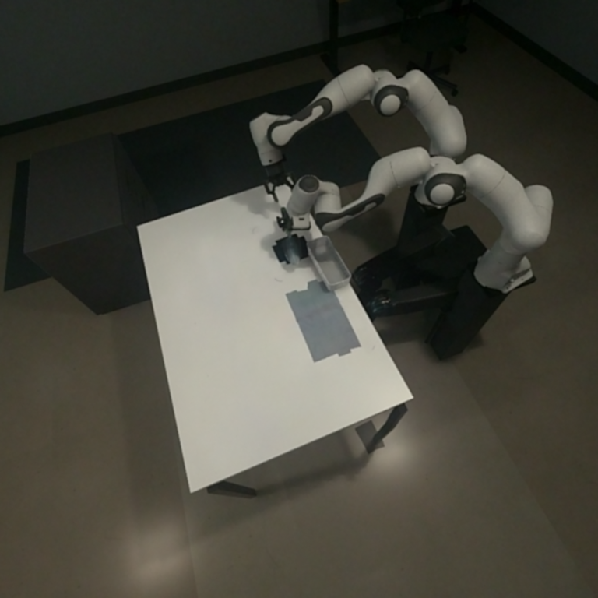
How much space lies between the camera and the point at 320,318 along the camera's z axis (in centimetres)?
142.6

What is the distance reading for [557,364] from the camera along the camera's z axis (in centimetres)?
201.9

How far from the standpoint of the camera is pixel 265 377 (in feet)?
4.33

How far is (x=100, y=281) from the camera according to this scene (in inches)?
84.06

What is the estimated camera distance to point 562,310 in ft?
7.16

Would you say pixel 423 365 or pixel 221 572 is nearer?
pixel 221 572

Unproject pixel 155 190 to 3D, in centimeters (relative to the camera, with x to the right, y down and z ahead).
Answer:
(-118.0, -89.2, 298.8)

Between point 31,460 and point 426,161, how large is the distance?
2.41 m

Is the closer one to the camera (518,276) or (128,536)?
(518,276)

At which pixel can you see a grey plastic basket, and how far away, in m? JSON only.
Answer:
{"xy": [341, 275], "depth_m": 1.518}

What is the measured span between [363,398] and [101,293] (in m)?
1.76

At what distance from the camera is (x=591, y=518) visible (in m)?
1.65

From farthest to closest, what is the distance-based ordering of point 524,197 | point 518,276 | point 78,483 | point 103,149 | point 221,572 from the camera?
point 103,149, point 78,483, point 221,572, point 518,276, point 524,197

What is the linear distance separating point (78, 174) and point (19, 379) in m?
1.29

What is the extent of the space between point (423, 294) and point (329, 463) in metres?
0.97

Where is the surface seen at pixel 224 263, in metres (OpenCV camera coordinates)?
(-0.327, -0.156, 1.599)

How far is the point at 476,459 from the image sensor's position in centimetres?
181.1

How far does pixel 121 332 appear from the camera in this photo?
7.658 feet
